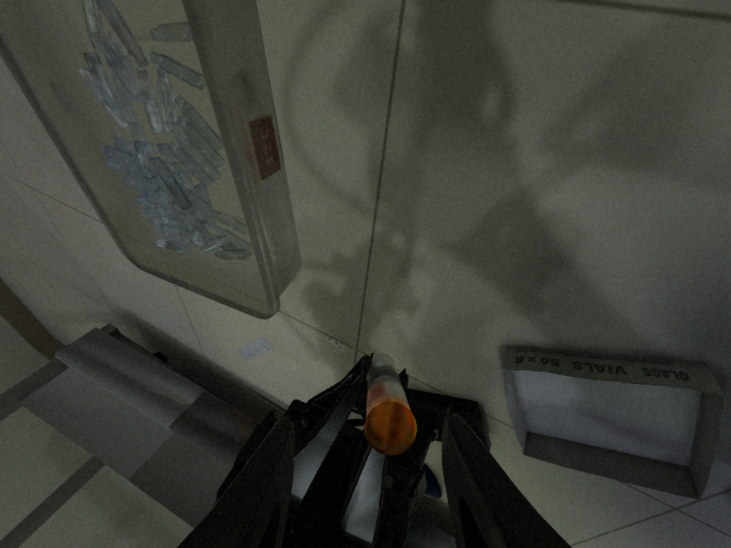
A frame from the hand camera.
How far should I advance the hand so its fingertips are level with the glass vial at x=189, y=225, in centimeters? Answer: 33.2
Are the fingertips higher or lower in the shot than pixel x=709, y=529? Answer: higher
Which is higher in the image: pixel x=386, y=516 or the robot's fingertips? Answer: the robot's fingertips
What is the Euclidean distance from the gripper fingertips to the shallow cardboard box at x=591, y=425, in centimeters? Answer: 36.5
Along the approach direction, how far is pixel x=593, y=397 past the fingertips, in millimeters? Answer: 166
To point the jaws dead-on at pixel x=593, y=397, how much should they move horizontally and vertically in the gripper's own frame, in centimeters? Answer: right by 22.5 / down by 17.3
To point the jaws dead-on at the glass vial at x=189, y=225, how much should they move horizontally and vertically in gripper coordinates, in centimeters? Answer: left by 23.0 / down by 5.2
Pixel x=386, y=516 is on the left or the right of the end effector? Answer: right
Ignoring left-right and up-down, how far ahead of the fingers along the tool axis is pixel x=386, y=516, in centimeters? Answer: 3.2
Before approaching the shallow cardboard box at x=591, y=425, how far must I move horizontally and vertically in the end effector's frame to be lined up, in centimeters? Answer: right by 23.9 / down by 21.8
